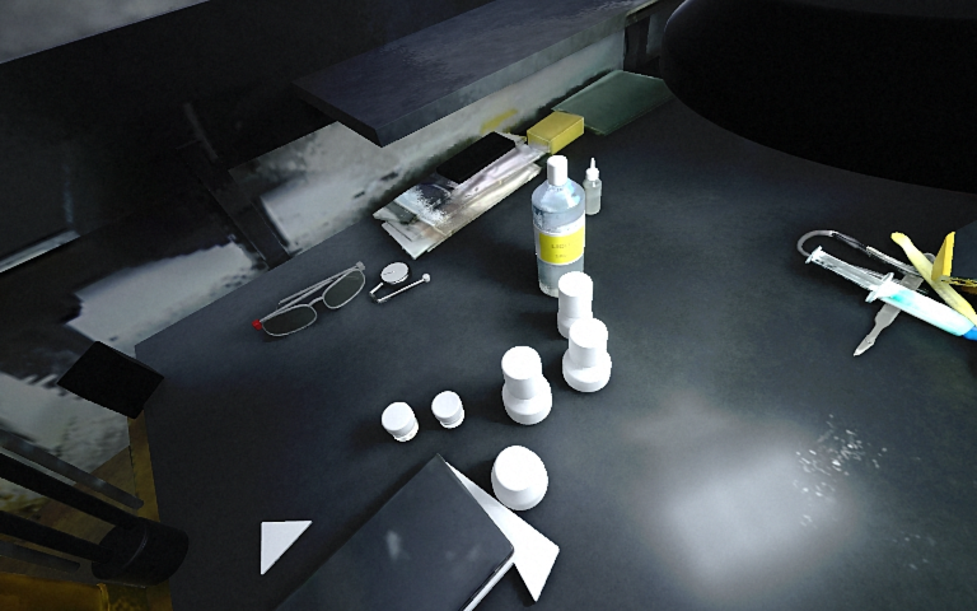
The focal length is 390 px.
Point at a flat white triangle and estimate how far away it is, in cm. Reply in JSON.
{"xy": [275, 533], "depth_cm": 29.5}
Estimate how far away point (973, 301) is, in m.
0.331
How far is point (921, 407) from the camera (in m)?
0.283
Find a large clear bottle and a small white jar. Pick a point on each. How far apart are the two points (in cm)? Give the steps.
Large clear bottle: at (568, 233), depth ≈ 34.3 cm
Small white jar: at (510, 477), depth ≈ 26.9 cm
Offset across the image ≈ 18.9 cm
Depth offset = 34.3 − 26.9 = 7.4 cm
Distance = √(offset across the image² + depth offset²) = √(18.9² + 7.4²) = 20.3 cm
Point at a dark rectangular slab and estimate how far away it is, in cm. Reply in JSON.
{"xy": [434, 542], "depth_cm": 26.2}
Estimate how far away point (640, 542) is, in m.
0.257
